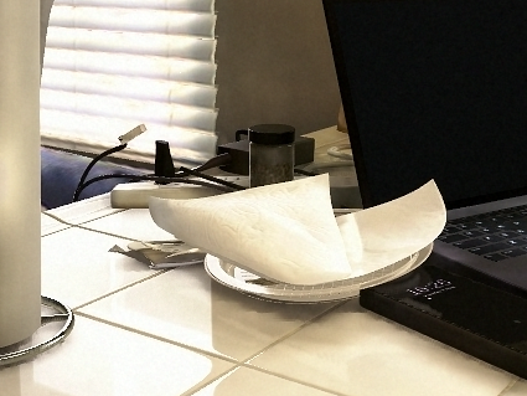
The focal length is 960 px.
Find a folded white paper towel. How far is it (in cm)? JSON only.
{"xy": [267, 243], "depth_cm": 71.9}
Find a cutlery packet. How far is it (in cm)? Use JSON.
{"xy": [156, 260], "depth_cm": 78.4}
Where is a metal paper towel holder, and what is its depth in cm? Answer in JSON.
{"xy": [39, 349], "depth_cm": 61.9}
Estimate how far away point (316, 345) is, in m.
0.65
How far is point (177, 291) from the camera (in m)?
0.74
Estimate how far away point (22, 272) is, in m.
0.62
